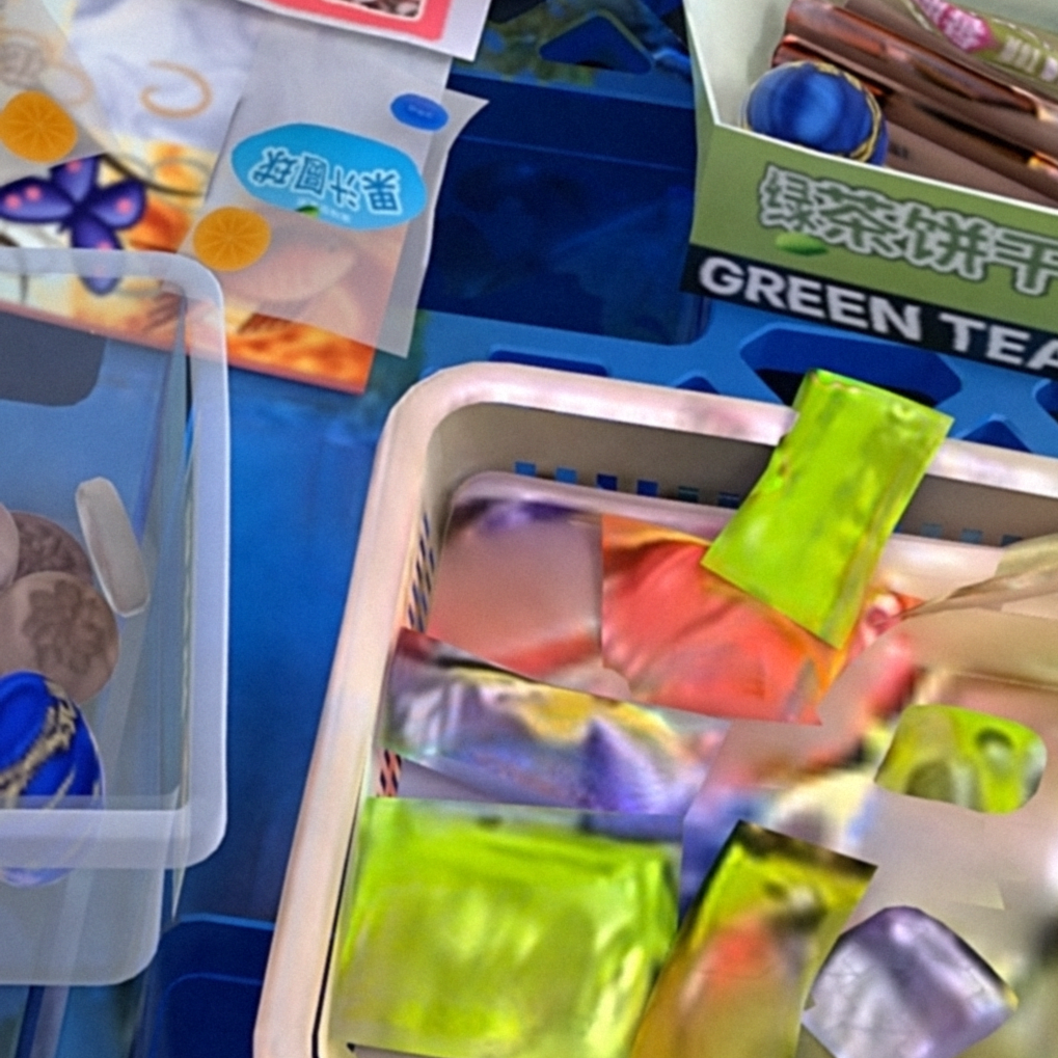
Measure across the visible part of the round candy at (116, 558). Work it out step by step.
Real span ≈ 4.2 cm
Opposite edges: (90, 479), (135, 613)
Span in pixels = sqrt((135 - 90)^2 + (613 - 479)^2) = 141 px
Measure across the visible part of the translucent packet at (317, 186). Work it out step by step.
Real span ≈ 7.2 cm
Opposite edges: (219, 155), (432, 223)
Span in pixels = sqrt((432 - 219)^2 + (223 - 155)^2) = 224 px
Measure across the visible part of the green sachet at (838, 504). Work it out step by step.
Real span ≈ 4.1 cm
Opposite edges: (767, 469), (891, 531)
Span in pixels = sqrt((891 - 767)^2 + (531 - 469)^2) = 139 px
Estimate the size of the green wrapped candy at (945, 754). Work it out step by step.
Real span ≈ 4.3 cm
Opposite edges: (891, 742), (1041, 776)
Span in pixels = sqrt((1041 - 891)^2 + (776 - 742)^2) = 154 px
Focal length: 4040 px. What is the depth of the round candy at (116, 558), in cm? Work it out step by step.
Distance from the camera = focal length * real span / span in pixels = 4040 * 4.2 / 141 = 120.3 cm
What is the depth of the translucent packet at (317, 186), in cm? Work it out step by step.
Distance from the camera = focal length * real span / span in pixels = 4040 * 7.2 / 224 = 129.9 cm
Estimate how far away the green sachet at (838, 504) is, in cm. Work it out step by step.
Distance from the camera = focal length * real span / span in pixels = 4040 * 4.1 / 139 = 119.2 cm
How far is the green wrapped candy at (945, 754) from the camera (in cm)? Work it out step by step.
Distance from the camera = focal length * real span / span in pixels = 4040 * 4.3 / 154 = 112.8 cm
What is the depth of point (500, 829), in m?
1.111
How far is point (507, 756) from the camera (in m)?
1.123
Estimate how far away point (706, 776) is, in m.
1.135
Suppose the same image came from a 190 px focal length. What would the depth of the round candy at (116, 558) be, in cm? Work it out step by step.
Distance from the camera = focal length * real span / span in pixels = 190 * 4.2 / 141 = 5.7 cm
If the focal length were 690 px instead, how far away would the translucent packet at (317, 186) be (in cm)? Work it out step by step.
Distance from the camera = focal length * real span / span in pixels = 690 * 7.2 / 224 = 22.2 cm
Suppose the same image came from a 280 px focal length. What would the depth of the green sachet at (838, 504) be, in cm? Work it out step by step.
Distance from the camera = focal length * real span / span in pixels = 280 * 4.1 / 139 = 8.3 cm
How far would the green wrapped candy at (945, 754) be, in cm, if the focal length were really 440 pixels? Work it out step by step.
Distance from the camera = focal length * real span / span in pixels = 440 * 4.3 / 154 = 12.3 cm
